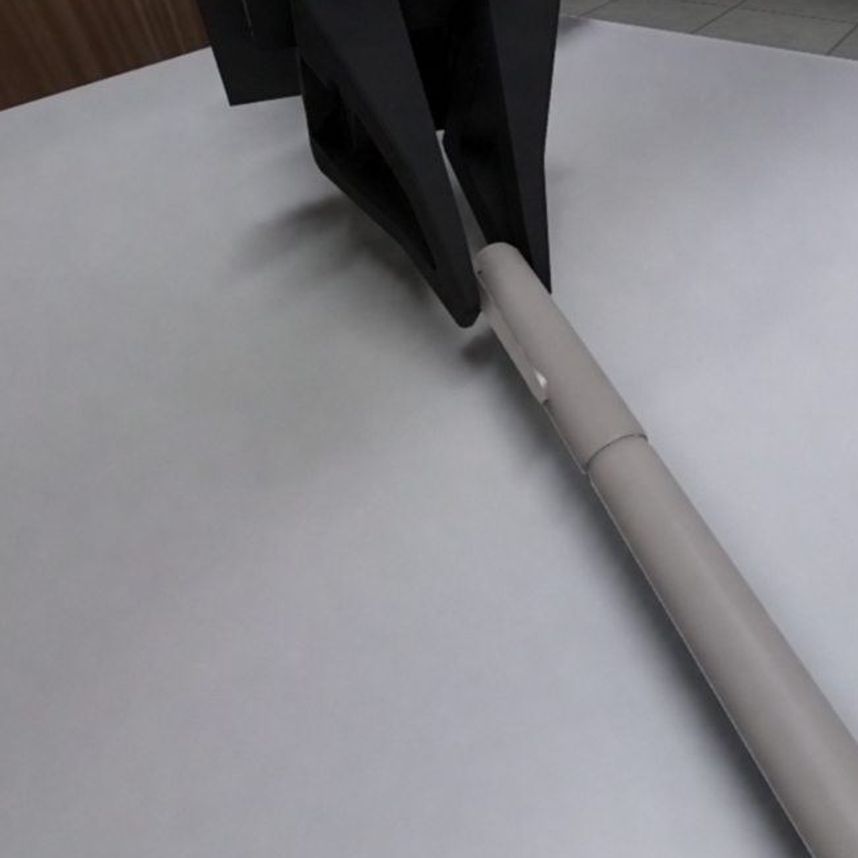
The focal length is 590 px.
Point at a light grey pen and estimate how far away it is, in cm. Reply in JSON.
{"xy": [815, 745], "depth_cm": 7.7}
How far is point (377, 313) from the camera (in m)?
0.18
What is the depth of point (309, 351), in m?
0.17
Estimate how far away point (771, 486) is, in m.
0.13
